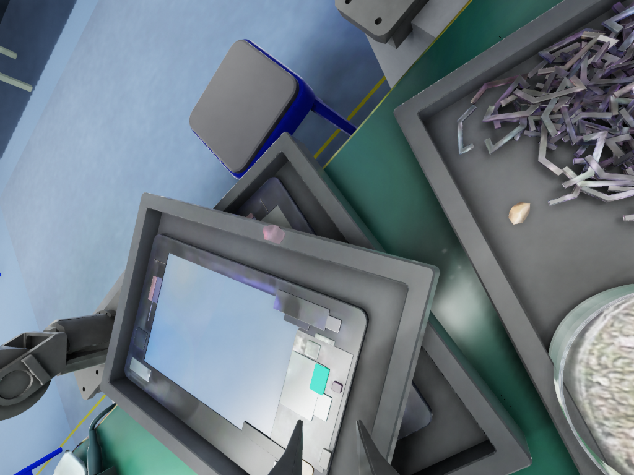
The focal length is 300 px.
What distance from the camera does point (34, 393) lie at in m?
0.30

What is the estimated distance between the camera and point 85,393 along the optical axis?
410 mm

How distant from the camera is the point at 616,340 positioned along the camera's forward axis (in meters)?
0.16

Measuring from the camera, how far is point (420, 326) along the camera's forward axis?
0.18m

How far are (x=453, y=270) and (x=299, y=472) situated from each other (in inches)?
6.52

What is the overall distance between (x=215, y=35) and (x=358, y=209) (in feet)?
5.32

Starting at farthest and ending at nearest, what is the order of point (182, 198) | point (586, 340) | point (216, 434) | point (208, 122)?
point (182, 198)
point (208, 122)
point (216, 434)
point (586, 340)

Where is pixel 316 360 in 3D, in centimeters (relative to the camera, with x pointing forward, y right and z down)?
(22.2, -0.1, 9.0)

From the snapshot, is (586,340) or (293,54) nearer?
(586,340)

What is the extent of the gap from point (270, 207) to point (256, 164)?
42mm

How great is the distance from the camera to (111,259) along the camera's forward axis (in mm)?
1725

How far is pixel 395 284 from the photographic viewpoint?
0.21 meters

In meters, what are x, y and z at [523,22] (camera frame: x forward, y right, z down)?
(0.221, 0.151, -0.157)

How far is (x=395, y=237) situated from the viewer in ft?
0.83

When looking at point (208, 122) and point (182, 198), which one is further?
point (182, 198)

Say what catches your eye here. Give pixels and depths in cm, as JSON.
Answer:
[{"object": "tablet", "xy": [251, 394], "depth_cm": 24.7}, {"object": "stool", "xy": [238, 122], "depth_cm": 72.9}]

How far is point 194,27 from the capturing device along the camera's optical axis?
154.7cm

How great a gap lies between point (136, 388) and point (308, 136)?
3.408 feet
